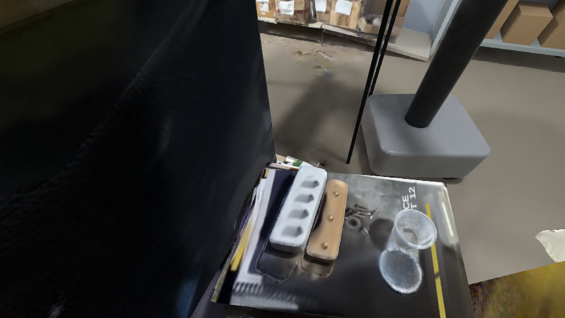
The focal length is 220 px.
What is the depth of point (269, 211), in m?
0.372
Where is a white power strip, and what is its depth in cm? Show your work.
Pixel: (312, 178)
Opposite edges: (284, 251), (312, 166)
Apparent size = sqrt((312 - 284)^2 + (251 - 166)^2) = 89 px
Actual size ≈ 14.2 cm
Depth = focal length * actual size / apparent size = 220 * 14.2 / 89 = 35.1 cm
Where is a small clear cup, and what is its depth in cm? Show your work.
Pixel: (404, 217)
Opposite edges: (414, 209), (414, 248)
Apparent size = 248 - 209 = 39 px
Actual size ≈ 5.4 cm
Depth = focal length * actual size / apparent size = 220 * 5.4 / 39 = 30.5 cm
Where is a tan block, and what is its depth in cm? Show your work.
Pixel: (337, 192)
Opposite edges: (319, 261), (338, 180)
Apparent size = sqrt((338 - 319)^2 + (261 - 180)^2) = 83 px
Actual size ≈ 13.4 cm
Depth = focal length * actual size / apparent size = 220 * 13.4 / 83 = 35.5 cm
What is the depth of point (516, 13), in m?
1.713
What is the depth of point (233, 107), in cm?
31.2
